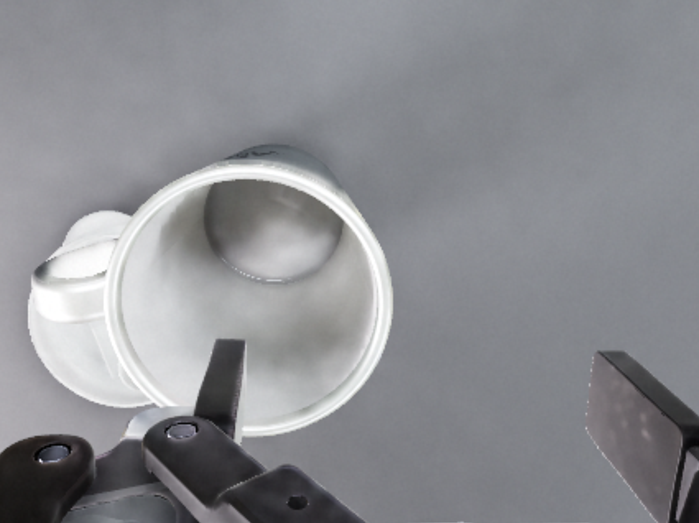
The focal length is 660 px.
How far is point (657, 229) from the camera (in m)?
0.325
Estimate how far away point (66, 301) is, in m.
0.213
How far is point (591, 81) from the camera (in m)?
0.308
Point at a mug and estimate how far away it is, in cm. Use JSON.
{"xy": [260, 242], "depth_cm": 31.1}
